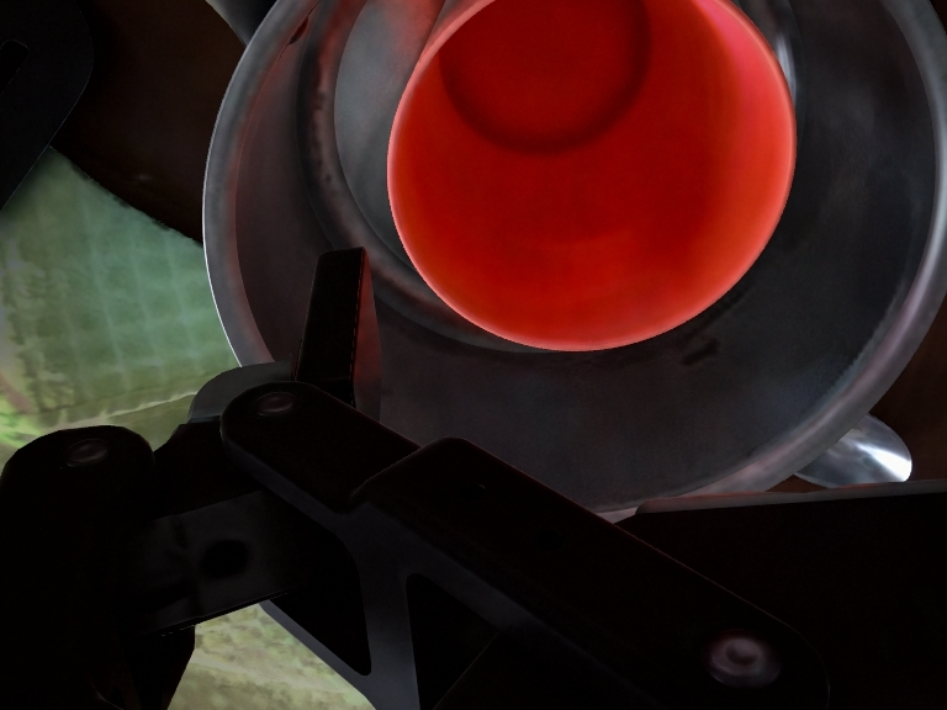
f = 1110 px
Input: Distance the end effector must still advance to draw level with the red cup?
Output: 11 cm
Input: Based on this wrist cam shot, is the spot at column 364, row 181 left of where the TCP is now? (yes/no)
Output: yes
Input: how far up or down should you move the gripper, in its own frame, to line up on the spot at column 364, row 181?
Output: 4 cm down
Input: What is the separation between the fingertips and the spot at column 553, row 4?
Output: 12 cm
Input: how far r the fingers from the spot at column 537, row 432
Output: 12 cm
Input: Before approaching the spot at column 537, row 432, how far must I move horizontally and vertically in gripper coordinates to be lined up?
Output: 1 cm to the left, then 9 cm down
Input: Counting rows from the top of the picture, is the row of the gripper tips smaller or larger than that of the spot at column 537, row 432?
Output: smaller
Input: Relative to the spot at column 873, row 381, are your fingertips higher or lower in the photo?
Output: higher
